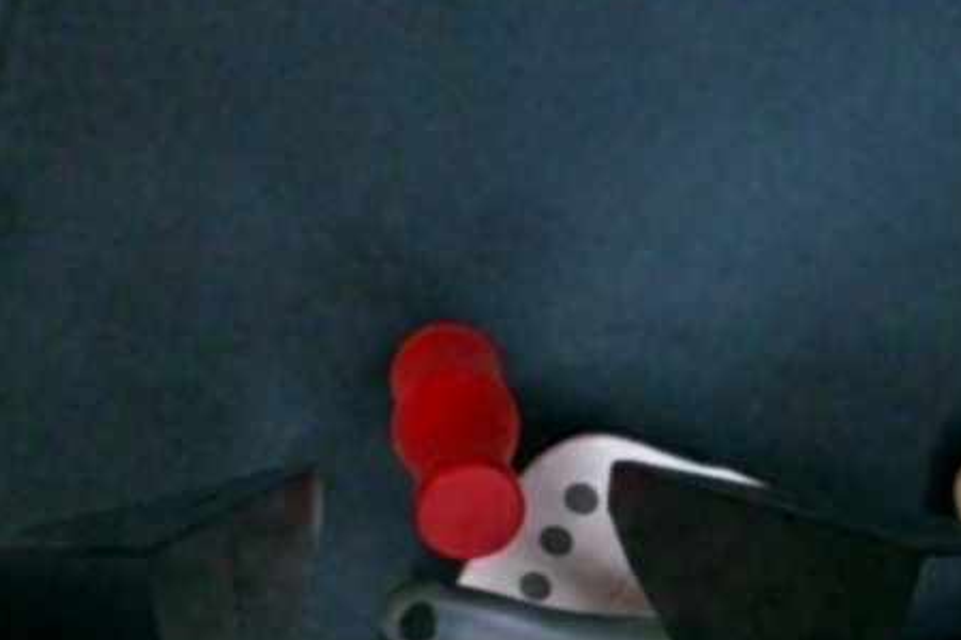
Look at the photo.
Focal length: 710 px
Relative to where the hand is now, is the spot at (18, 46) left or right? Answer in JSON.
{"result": "left"}
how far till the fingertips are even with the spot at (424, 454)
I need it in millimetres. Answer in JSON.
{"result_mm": 6}
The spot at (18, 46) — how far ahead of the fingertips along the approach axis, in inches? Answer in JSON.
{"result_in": 2.4}
